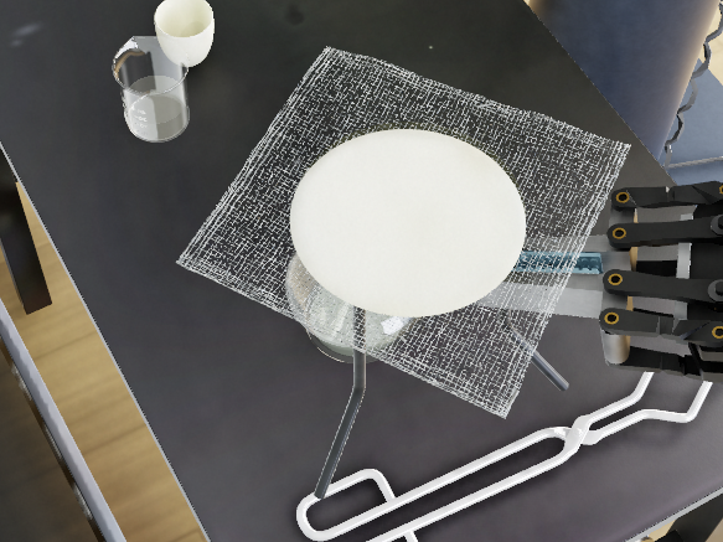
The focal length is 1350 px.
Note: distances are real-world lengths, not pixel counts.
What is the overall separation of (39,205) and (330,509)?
0.974ft

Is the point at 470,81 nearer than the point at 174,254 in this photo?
No

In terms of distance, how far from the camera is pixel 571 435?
2.720ft

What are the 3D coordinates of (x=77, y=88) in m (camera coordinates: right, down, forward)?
(-0.207, -0.133, 0.974)

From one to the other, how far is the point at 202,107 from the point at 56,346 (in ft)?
2.650

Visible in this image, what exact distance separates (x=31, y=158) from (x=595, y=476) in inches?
17.41

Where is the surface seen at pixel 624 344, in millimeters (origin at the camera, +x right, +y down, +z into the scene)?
(116, 32, 597)

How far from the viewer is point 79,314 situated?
67.92 inches

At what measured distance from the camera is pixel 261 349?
34.23 inches

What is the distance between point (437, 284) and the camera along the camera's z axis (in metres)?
0.568

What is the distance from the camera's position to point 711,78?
5.280ft

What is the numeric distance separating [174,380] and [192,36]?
25.2 cm

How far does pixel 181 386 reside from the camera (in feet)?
2.799

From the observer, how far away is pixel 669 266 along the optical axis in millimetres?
632

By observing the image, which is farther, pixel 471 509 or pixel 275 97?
pixel 275 97

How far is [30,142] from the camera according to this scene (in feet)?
3.109

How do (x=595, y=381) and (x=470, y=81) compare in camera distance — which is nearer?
(x=595, y=381)
